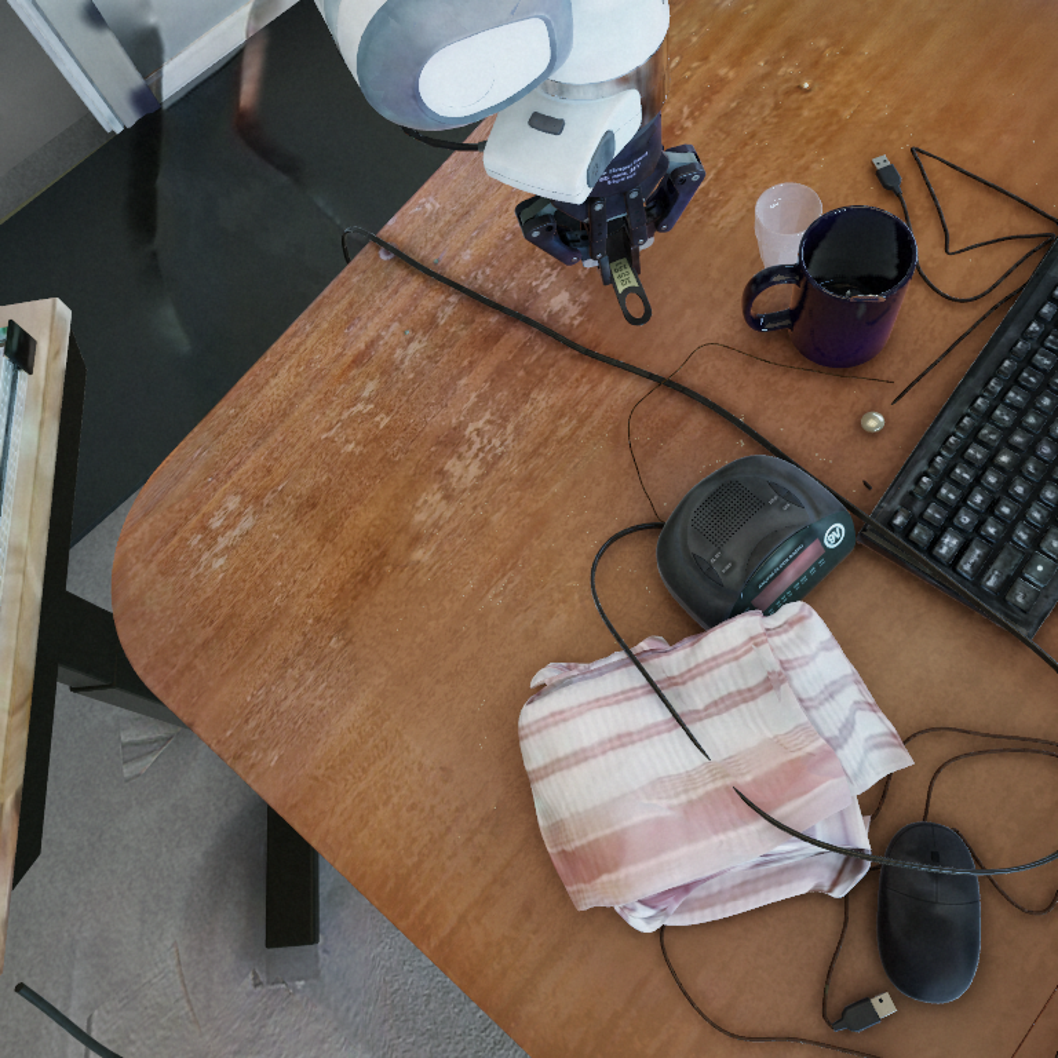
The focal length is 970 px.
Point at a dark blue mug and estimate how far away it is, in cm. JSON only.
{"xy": [825, 248], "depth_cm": 74.5}
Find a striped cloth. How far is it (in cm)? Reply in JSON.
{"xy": [755, 729], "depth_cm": 61.7}
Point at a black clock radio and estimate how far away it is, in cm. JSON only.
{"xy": [751, 547], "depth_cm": 67.7}
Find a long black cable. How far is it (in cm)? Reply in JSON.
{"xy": [908, 550], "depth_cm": 68.1}
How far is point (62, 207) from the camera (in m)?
2.016
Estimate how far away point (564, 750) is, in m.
0.620
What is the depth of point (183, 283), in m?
1.896
